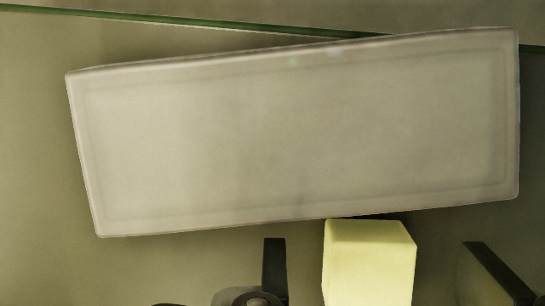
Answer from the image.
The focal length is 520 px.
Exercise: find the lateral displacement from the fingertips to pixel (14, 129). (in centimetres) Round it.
12 cm left
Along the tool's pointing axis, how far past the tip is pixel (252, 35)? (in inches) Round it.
~1 in
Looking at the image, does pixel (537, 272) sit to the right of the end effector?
yep
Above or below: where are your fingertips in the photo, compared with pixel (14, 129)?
below
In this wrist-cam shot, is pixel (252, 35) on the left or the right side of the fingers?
left
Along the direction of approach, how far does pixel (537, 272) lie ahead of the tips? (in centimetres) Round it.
~2 cm
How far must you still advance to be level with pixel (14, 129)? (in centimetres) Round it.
~2 cm
